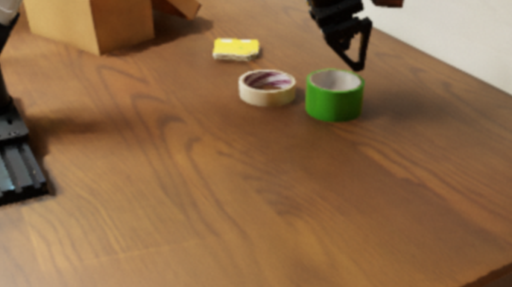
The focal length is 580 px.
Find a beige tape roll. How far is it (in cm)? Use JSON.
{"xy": [275, 94], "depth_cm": 89.6}
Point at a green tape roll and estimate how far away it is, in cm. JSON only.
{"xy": [345, 91], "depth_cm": 85.0}
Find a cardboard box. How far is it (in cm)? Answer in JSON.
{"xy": [107, 9], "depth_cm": 100.6}
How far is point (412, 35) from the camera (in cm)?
116.5
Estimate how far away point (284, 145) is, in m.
0.809
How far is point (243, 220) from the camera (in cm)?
66.0
